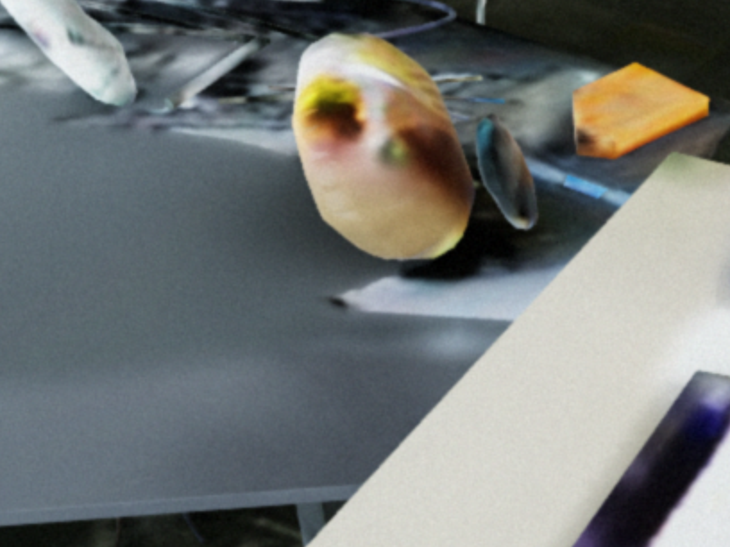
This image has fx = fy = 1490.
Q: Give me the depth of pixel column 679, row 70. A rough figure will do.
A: Approximately 3.2 m.
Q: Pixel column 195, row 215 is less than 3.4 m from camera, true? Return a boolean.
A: true
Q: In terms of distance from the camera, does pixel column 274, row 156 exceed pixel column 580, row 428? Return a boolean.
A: true
